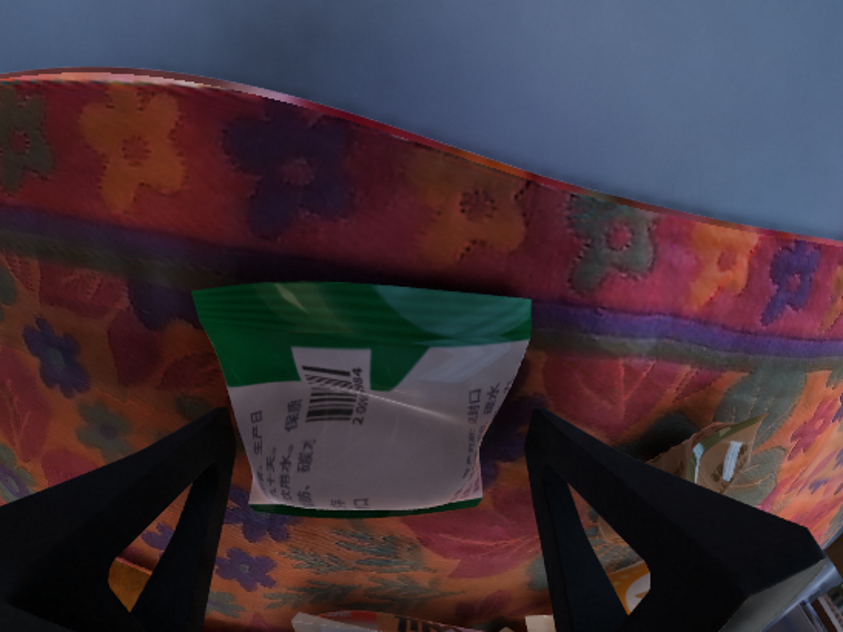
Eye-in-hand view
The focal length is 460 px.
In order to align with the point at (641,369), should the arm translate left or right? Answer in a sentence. Relative to the gripper, the point at (641,369) is on the right.
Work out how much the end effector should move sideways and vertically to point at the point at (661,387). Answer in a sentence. Aligning the claw with the point at (661,387) in the gripper's own frame takes 8.7 cm right and 0.2 cm up.
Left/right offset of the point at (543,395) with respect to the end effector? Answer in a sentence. The left-right offset of the point at (543,395) with respect to the end effector is 4.5 cm right.
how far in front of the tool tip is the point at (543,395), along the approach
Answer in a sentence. Looking down the gripper's axis, the fingertips are behind the point at (543,395) by 1.0 cm.
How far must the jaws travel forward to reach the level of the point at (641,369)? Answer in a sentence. The approach-axis offset between the TCP and the point at (641,369) is 1.0 cm.
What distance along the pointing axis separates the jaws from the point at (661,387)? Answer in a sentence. The axial distance from the jaws to the point at (661,387) is 1.1 cm.
